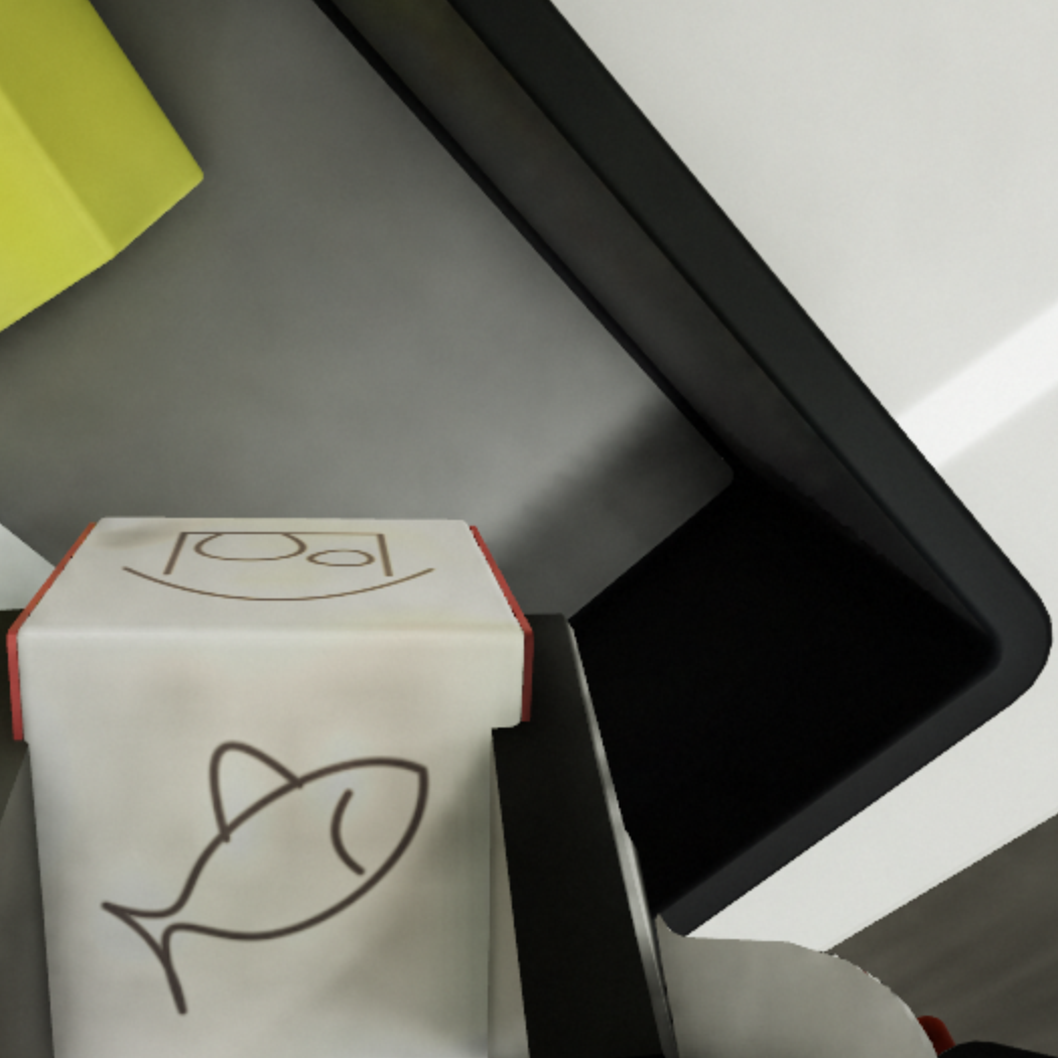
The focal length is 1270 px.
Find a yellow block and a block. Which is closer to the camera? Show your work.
Yellow block: at (43, 101), depth ≈ 13.5 cm
Block: at (188, 659), depth ≈ 7.2 cm
Comparison: 7.2 < 13.5
Closer: block
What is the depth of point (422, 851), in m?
0.076
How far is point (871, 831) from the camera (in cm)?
20.6
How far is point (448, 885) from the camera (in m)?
0.076
